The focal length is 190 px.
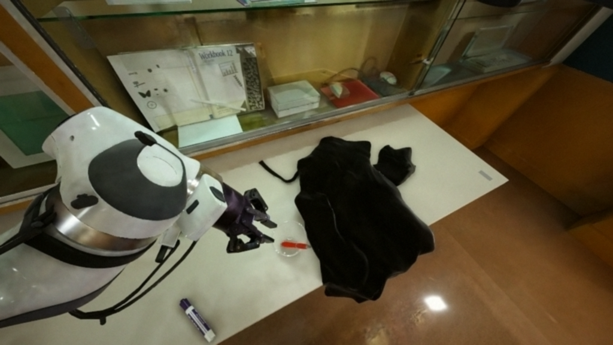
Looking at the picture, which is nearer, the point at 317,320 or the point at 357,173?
the point at 357,173

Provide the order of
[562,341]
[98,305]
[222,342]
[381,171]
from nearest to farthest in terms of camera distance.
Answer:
[98,305] → [381,171] → [222,342] → [562,341]

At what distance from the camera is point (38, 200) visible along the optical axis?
16.3cm

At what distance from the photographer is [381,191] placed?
2.187ft

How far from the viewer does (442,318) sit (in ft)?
3.706

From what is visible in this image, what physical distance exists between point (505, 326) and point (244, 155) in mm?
1735

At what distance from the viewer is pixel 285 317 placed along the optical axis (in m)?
1.095

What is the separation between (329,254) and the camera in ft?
1.689

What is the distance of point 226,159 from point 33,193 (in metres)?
0.499

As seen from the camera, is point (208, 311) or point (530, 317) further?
point (530, 317)

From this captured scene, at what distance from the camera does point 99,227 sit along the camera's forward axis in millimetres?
160

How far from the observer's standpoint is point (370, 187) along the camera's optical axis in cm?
67.3

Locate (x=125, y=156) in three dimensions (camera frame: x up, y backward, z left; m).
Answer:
(0.015, -0.178, 0.166)

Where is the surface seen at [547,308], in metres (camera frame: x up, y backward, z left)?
(-0.835, -1.190, -1.477)

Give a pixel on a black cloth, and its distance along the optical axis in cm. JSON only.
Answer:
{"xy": [363, 206], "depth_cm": 63.7}

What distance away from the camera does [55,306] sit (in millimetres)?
179

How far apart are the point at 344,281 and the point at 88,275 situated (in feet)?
1.614

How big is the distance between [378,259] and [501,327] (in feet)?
4.151
